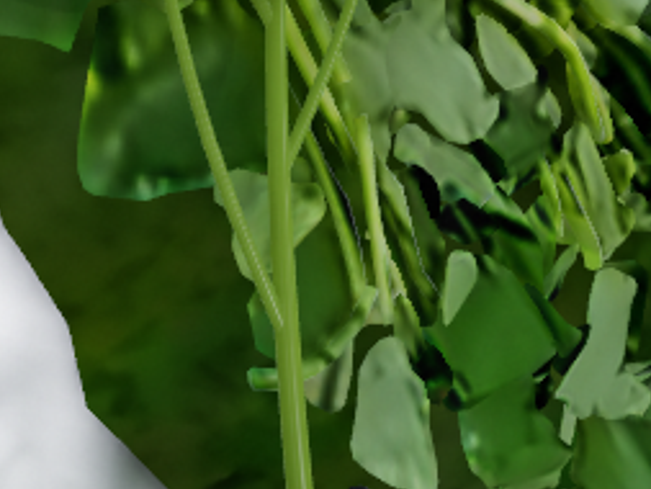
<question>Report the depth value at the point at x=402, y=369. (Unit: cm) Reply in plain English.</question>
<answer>Looking through the camera, the point at x=402, y=369 is about 17.8 centimeters away.</answer>
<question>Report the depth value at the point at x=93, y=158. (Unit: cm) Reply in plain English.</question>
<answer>Looking through the camera, the point at x=93, y=158 is about 15.1 centimeters away.</answer>
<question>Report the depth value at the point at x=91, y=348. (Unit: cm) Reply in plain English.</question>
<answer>Looking through the camera, the point at x=91, y=348 is about 24.6 centimeters away.</answer>
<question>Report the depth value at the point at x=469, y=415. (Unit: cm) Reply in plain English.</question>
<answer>Looking through the camera, the point at x=469, y=415 is about 20.6 centimeters away.</answer>
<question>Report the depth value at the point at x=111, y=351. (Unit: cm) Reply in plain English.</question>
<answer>Looking through the camera, the point at x=111, y=351 is about 24.5 centimeters away.</answer>
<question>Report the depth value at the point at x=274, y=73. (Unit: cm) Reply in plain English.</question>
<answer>Looking through the camera, the point at x=274, y=73 is about 14.2 centimeters away.</answer>
